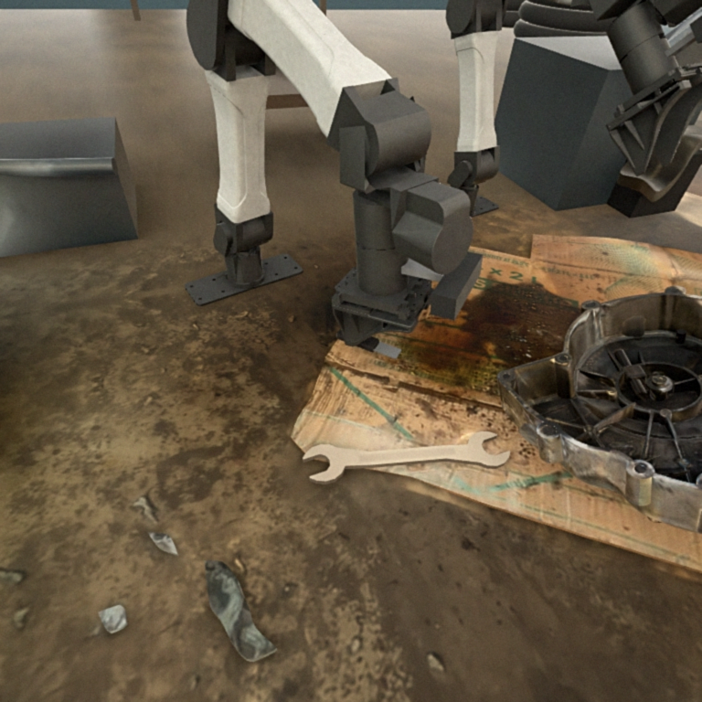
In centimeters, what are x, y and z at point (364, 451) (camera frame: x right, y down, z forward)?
(1.6, 11.9, 53.9)

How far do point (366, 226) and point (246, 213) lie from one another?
0.288 meters

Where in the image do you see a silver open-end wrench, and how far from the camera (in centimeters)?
(367, 460), 53.0 centimeters

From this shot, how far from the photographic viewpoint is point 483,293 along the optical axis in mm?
772

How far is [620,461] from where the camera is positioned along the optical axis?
1.412ft

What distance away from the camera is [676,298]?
1.903 feet

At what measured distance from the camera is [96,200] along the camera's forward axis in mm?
811

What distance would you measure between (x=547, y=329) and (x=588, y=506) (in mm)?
301

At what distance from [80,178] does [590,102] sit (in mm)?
971

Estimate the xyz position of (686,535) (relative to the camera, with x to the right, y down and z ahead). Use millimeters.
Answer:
(358, 197, 485)

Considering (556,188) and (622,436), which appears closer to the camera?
(622,436)

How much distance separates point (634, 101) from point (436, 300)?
474 mm

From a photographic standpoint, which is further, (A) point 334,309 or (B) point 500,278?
(B) point 500,278

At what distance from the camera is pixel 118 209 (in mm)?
834

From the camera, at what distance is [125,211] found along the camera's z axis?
33.10 inches

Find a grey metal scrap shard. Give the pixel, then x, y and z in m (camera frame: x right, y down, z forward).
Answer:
[118, 617], at (-0.210, 0.241, 0.410)

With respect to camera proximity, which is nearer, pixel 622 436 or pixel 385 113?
pixel 385 113

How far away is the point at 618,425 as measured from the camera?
53.8cm

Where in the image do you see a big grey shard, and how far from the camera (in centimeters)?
(250, 641), 40.0 centimeters

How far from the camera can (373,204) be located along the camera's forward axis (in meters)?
0.429
